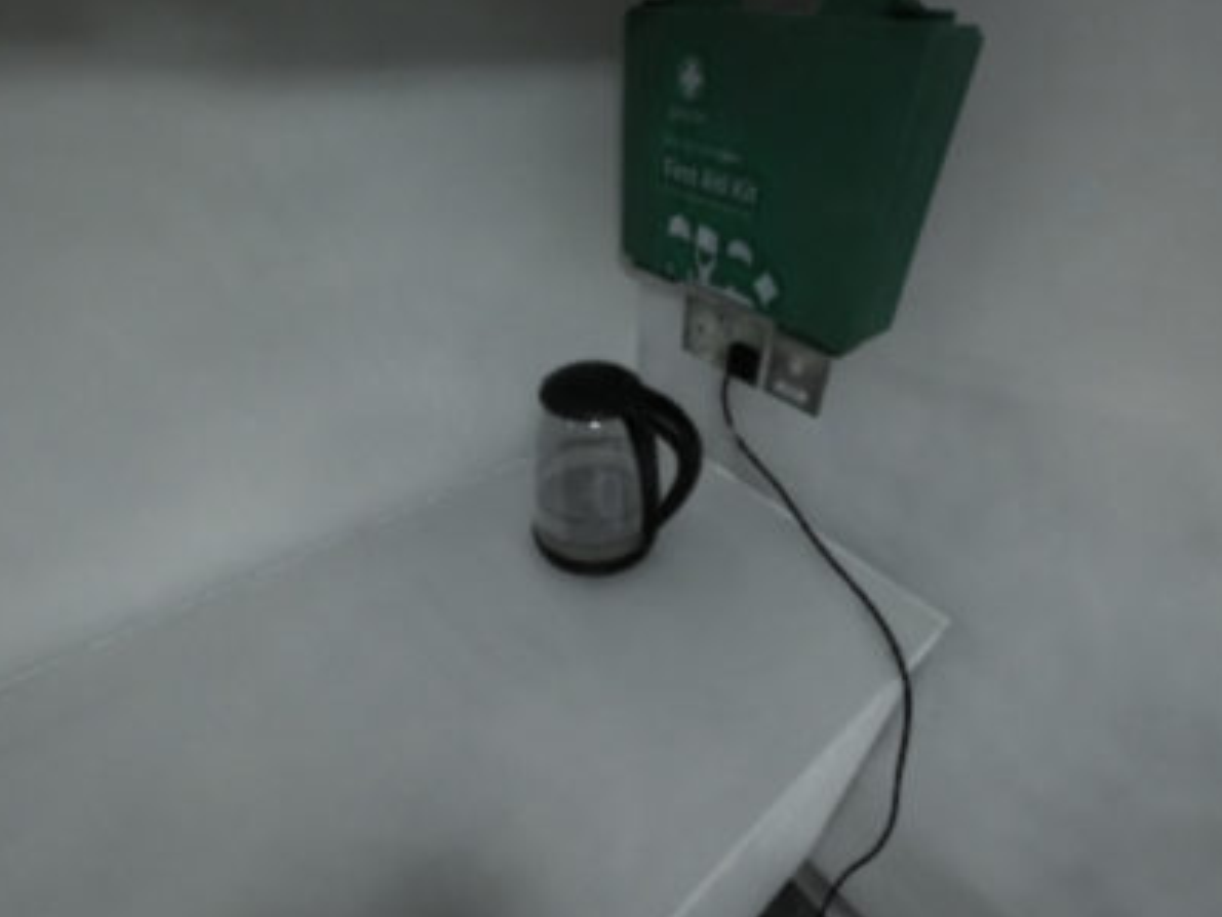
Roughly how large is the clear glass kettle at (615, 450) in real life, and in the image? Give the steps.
True size ≈ 22.9 cm
Edge pixels: (615, 363), (615, 556)
Apparent size = 556 - 363 = 193 px
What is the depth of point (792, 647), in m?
0.648
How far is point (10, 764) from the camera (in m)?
0.519
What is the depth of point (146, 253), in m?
0.488
